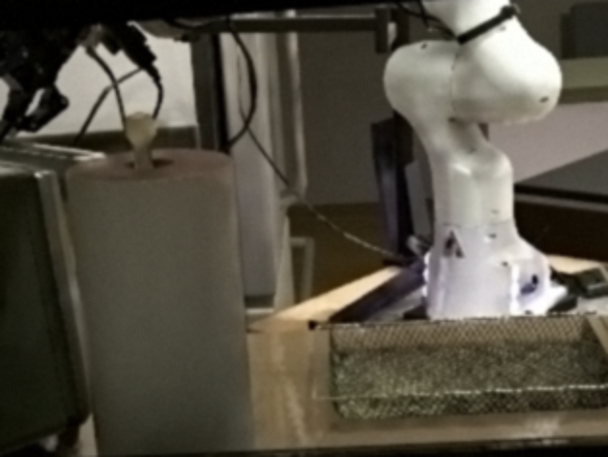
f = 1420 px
How far is point 504,402 from where the picture was taken?
1: 0.8 meters 2: 1.4 meters
2
distance camera the white paper towel roll located at 188,274
1: 1.1 meters 2: 3.9 meters 3: 1.7 meters 4: 2.5 meters
1
the depth at the frying basket located at 334,380?
1: 0.9 meters 2: 1.5 meters
2
What distance is point 68,261 from the camera at?
1: 0.9 meters 2: 1.3 meters
2
Let me know the depth of point 95,83.
1: 2.5 meters 2: 1.4 meters 3: 0.7 meters
1
Point 468,49 and point 134,355: which of them is farther from the lens?
1: point 468,49 2: point 134,355
1
What's the range from the camera to point 217,201?
1: 0.5 meters 2: 2.4 meters 3: 1.1 meters
3
